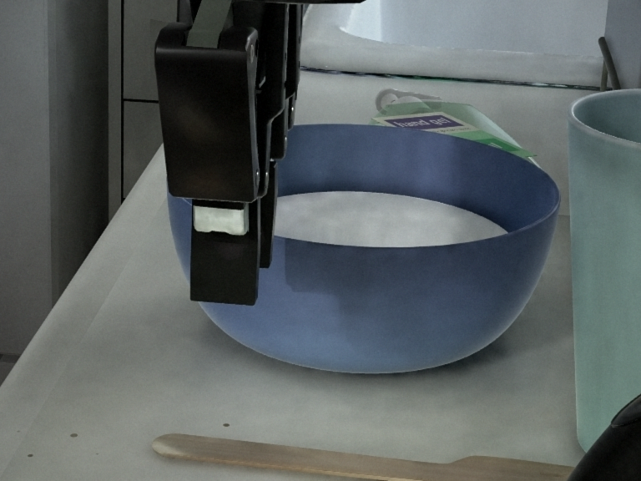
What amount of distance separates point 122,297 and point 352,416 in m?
0.15

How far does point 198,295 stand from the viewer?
0.53 meters

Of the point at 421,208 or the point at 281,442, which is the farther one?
the point at 421,208

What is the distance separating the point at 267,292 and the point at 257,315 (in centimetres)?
1.4

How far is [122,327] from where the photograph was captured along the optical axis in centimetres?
68.6

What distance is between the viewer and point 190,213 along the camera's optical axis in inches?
25.05

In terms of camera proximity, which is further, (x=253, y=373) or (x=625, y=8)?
(x=625, y=8)

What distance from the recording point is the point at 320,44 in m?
1.16

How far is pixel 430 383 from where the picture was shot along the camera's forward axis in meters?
0.65

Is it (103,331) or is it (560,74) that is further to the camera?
(560,74)

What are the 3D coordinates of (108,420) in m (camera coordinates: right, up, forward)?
(-0.081, -0.069, 0.600)

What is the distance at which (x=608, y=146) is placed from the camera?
52.9 cm

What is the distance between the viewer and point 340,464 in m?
0.57

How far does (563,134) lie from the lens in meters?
1.01

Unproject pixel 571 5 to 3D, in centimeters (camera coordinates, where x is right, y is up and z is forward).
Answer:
(26.8, 25.1, 168.3)

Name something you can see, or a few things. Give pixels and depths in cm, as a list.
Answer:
- wooden disposable fork (487, 468): 57.1 cm

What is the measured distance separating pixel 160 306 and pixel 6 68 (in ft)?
5.92

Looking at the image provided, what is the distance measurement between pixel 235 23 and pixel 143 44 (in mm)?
2018
